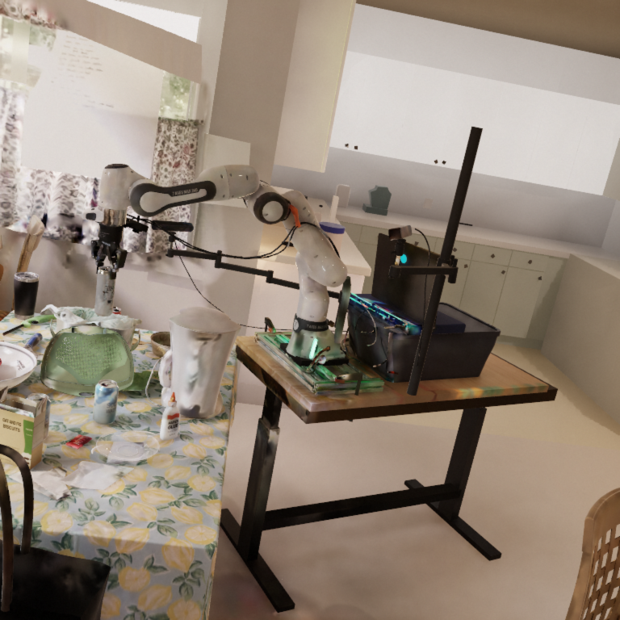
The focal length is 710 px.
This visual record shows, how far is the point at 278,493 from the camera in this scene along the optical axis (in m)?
3.300

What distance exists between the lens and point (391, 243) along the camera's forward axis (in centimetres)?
266.9

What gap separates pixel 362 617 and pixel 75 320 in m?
1.492

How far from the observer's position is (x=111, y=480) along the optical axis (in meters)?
1.808

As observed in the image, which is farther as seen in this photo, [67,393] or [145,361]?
[145,361]

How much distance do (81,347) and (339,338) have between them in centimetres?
90.4

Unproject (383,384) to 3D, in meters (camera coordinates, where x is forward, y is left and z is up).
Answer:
(2.516, -0.259, -0.265)

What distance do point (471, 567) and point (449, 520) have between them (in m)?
0.315

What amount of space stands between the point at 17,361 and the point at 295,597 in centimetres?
131.7

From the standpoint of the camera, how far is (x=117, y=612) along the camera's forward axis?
1660 millimetres

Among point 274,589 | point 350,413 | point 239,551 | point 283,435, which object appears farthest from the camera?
point 283,435

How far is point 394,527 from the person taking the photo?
3205 mm

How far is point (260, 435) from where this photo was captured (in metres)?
2.665

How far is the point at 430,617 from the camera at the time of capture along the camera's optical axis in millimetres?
2675

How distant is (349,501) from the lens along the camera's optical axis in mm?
2993

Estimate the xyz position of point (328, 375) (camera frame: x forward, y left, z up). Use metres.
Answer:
(2.476, -0.066, -0.230)

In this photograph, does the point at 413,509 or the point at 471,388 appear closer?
the point at 471,388
